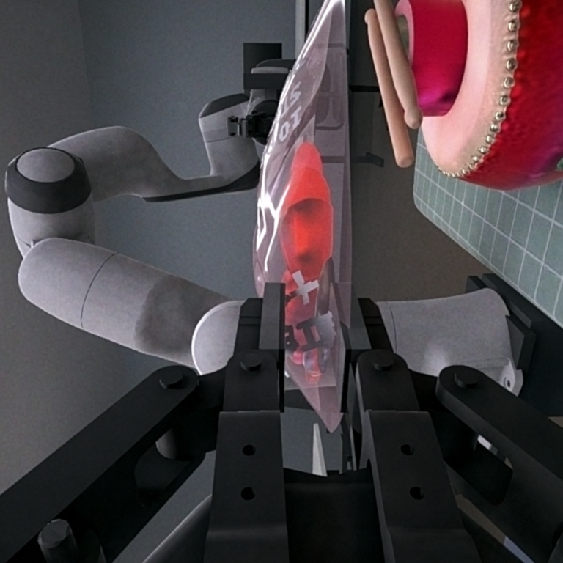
The clear bag located at 318,170 closer than the wooden drumstick located at 397,64?
yes

I need to know if point 163,197 is closer than 100 centimetres to the camera.
yes

Let me know the depth of point 417,88. Use cm. Leave out the unit.
42.7

Please tell me the depth of point 47,188 as seen from the camera. Use cm. Leave out the unit.
60.9

distance camera point 504,234
Use cm. Leave out the unit.
62.0

